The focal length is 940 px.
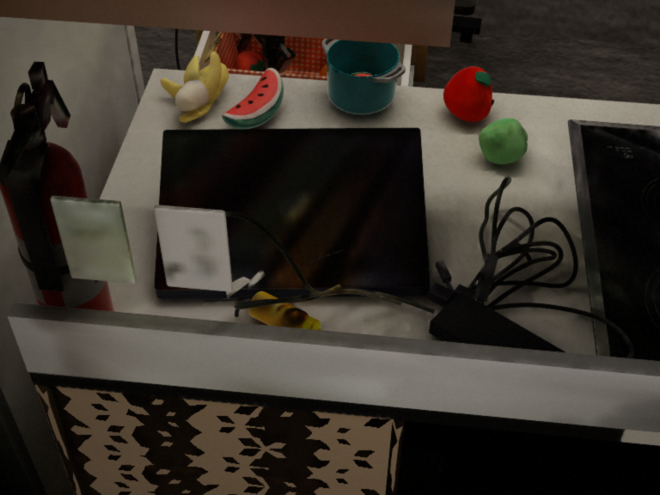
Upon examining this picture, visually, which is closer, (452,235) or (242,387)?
(242,387)

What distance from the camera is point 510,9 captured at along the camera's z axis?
10.987 feet

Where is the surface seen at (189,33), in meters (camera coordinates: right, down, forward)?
(-0.483, -0.737, 3.227)

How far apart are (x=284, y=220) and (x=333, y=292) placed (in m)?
0.14

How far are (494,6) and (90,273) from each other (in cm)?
267.8

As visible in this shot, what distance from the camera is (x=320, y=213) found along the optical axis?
1234mm

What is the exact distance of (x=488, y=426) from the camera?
110.5 centimetres

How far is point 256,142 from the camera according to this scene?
1273 mm

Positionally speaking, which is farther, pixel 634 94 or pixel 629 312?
pixel 634 94

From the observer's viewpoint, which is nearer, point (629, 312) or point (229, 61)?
point (629, 312)

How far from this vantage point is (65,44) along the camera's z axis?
136.2cm

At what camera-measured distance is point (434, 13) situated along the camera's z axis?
71.9cm

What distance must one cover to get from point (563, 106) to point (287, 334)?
0.70 metres

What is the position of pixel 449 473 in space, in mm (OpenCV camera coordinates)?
(211, 396, 1649)

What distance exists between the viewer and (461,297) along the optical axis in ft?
3.88

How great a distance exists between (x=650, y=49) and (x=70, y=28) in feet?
7.72

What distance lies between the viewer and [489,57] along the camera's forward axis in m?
3.14
